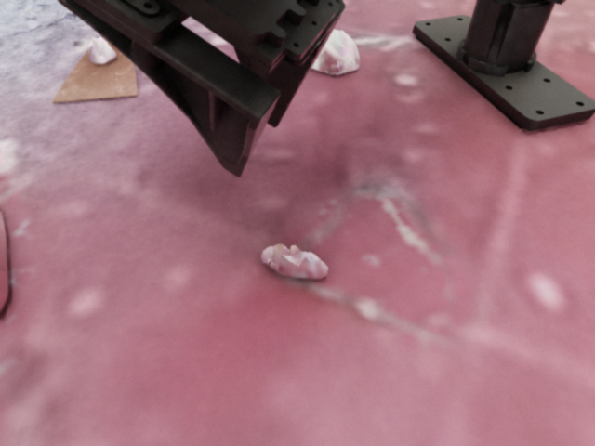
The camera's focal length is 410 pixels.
what is distance between point x=249, y=115 and point x=435, y=50
In inches, please. A rough figure will do.
Answer:
roughly 13 inches
Tell me the distance between point x=519, y=15 and point x=315, y=32. In inches, please. A rough figure will do.
Answer:
roughly 10 inches
Let me know the depth of point x=522, y=102. In inches, please. A rough figure will do.
Answer:
roughly 14 inches
Range to point x=519, y=15 (inches)? A rough figure will do.
Answer:
roughly 13 inches
Let me know the depth of point x=309, y=67. In inches, please. A rough figure will do.
Answer:
roughly 9 inches
